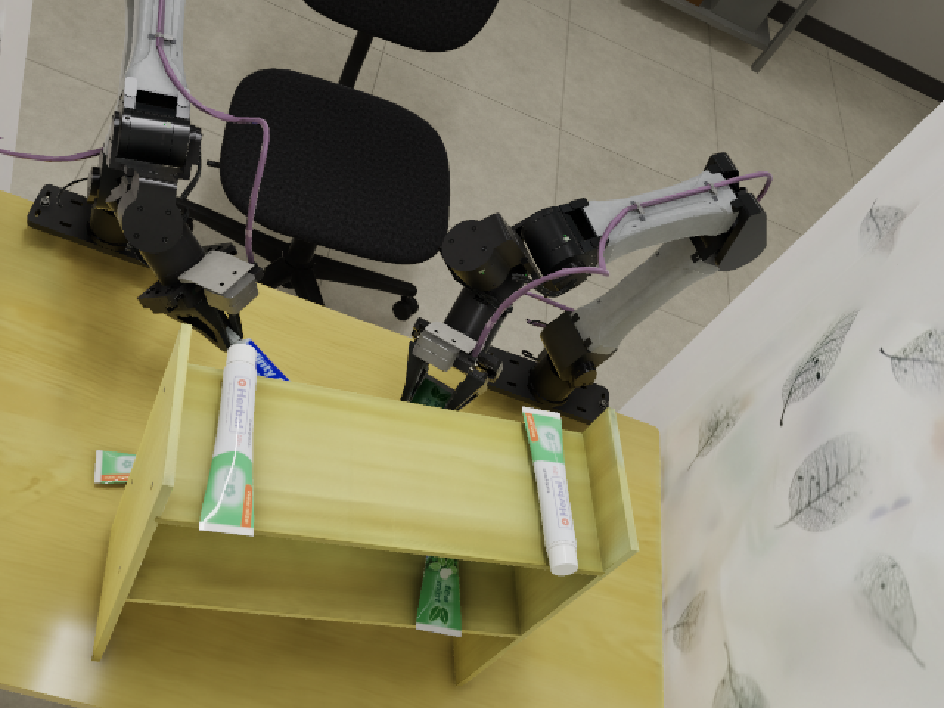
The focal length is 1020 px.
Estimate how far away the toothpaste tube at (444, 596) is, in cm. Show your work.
True span ≈ 4.1 cm
Edge pixels: (420, 596), (459, 596)
Span in pixels = 459 - 420 = 39 px
Distance = focal length * true span / span in pixels = 1020 * 4.1 / 39 = 107.2 cm
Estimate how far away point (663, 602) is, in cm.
143.5
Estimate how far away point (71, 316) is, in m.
1.267
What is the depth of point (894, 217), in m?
1.237
